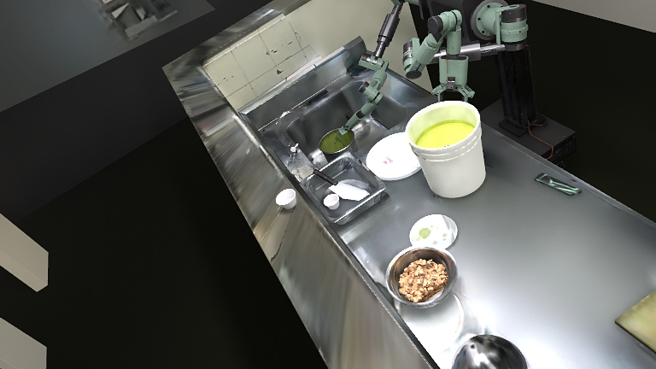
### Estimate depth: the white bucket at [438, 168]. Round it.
roughly 170 cm

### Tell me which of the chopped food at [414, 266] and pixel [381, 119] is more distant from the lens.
pixel [381, 119]

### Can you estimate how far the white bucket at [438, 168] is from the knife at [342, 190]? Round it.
roughly 46 cm

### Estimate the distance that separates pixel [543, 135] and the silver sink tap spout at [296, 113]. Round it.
roughly 133 cm

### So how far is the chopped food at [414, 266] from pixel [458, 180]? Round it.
roughly 36 cm

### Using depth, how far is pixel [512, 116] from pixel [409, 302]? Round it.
roughly 159 cm

